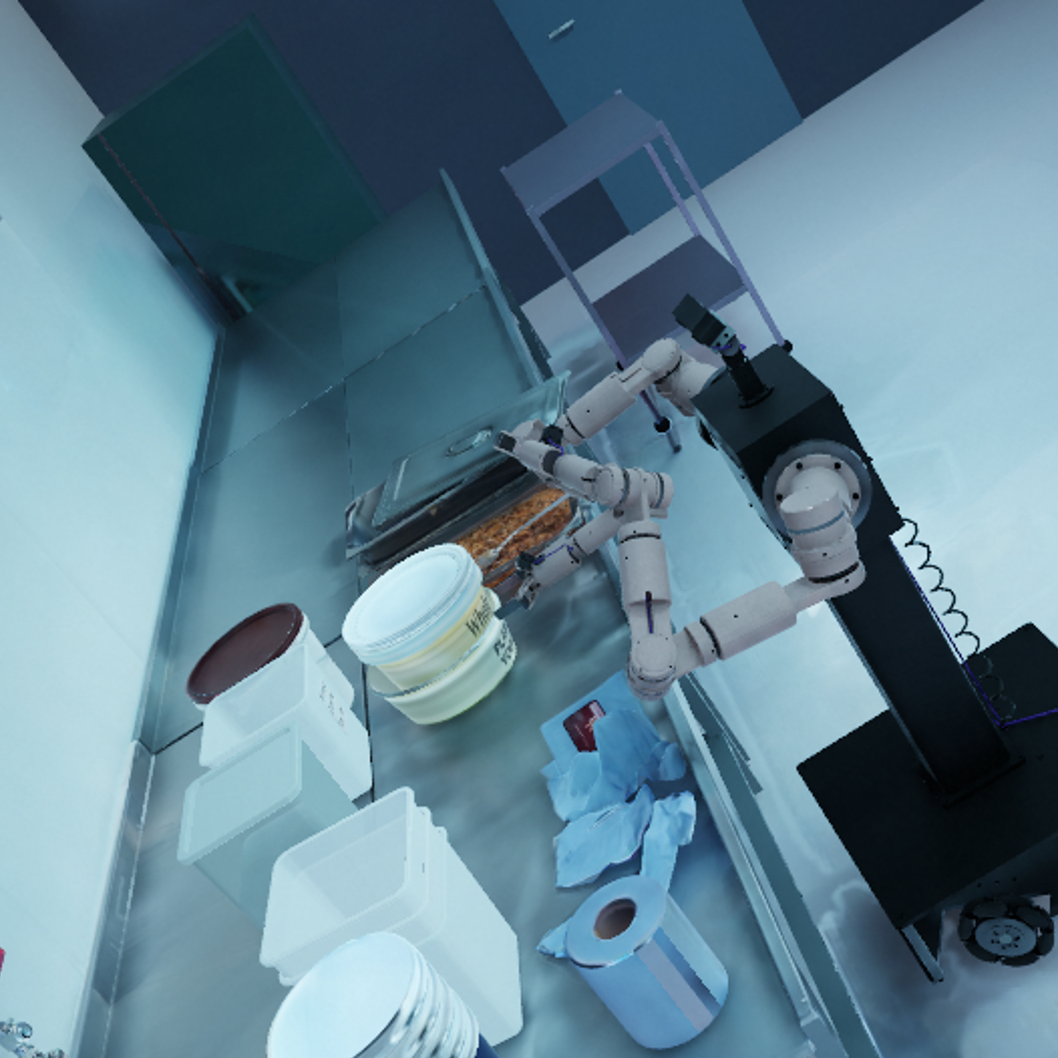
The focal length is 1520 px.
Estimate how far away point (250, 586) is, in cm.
406.2
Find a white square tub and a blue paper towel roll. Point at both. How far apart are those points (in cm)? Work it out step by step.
White square tub: at (340, 894), depth ≈ 222.2 cm
Blue paper towel roll: at (610, 924), depth ≈ 194.0 cm
Gap in the image plane ≈ 37.9 cm
Depth gap = 222.2 - 194.0 = 28.2 cm
Distance = sqrt(gap in the image plane^2 + depth gap^2) = sqrt(37.9^2 + 28.2^2) = 47.2 cm
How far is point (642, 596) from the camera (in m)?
2.105
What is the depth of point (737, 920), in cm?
203.2
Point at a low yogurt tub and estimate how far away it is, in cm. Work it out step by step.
Location: (455, 686)
Edges: (388, 701), (514, 650)
Size in pixels = sqrt((514 - 388)^2 + (701 - 650)^2) = 136 px
True size ≈ 26.1 cm
Depth = focal length * true size / size in pixels = 1520 * 26.1 / 136 = 291.7 cm
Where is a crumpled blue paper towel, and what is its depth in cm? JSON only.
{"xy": [676, 815], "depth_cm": 219.1}
